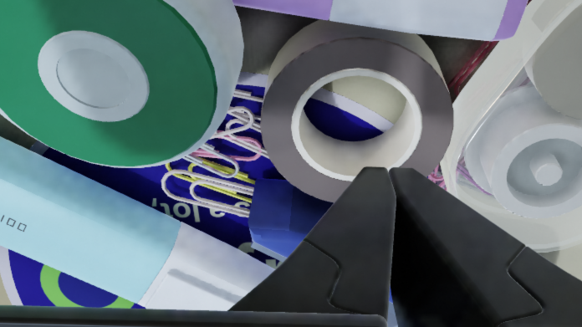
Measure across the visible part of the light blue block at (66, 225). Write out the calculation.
True span ≈ 2.4 cm
Opposite edges: (48, 265), (89, 178)
Span in pixels = √((89 − 48)² + (265 − 178)²) = 96 px
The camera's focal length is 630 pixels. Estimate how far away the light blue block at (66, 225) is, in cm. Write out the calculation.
Distance from the camera = focal length × true span / span in pixels = 630 × 2.4 / 96 = 15.8 cm
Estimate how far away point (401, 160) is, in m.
0.138
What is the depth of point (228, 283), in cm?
15.7
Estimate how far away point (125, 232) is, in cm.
15.1
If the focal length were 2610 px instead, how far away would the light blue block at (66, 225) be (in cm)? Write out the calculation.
Distance from the camera = focal length × true span / span in pixels = 2610 × 2.4 / 96 = 65.2 cm
